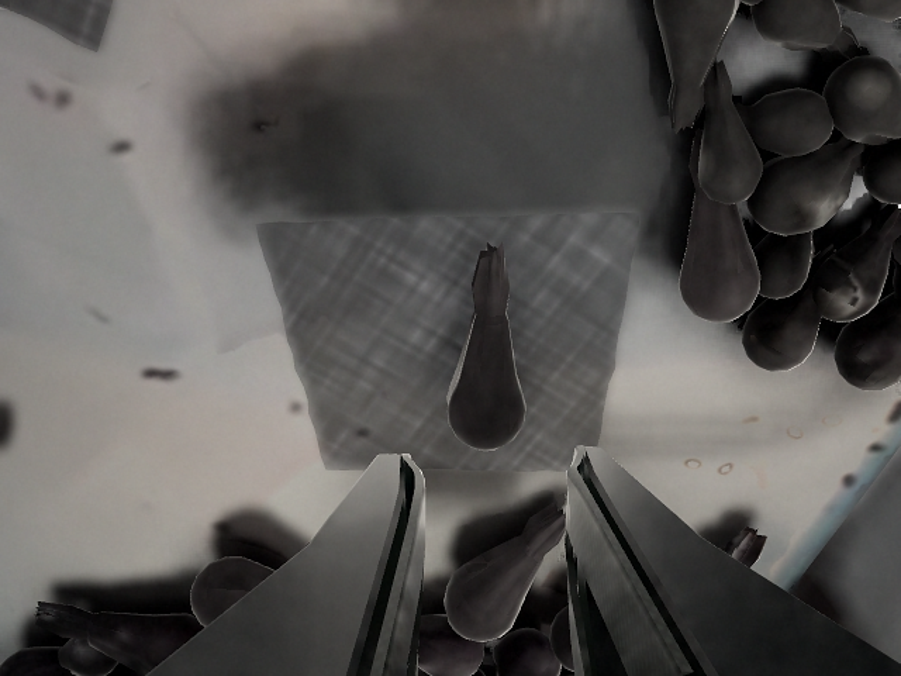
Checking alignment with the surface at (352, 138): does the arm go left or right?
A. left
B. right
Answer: A.
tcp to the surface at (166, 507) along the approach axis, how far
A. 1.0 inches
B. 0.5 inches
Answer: A.
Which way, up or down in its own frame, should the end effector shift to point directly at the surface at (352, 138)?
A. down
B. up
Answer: B.
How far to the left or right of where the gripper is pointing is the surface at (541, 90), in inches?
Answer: Right: 0.2 inches
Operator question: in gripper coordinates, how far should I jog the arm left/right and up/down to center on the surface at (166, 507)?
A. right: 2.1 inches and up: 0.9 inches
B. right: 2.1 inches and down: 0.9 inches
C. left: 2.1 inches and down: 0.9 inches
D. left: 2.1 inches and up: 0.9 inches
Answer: C.
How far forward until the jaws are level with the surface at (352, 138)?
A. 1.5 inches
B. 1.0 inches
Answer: B.
